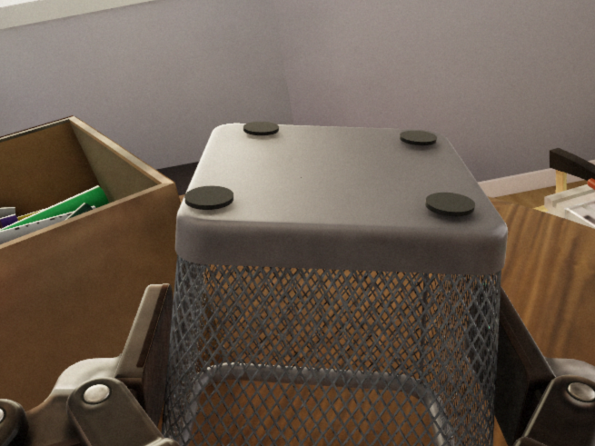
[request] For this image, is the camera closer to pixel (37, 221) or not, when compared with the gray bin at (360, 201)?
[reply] no
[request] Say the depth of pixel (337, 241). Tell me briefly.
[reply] It's 117 mm away.
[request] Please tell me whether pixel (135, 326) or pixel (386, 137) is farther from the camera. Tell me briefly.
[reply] Looks like pixel (386, 137).
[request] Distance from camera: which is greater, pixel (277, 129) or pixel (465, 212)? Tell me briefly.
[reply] The farther one is pixel (277, 129).
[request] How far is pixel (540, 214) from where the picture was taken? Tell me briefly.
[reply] It's 394 mm away.
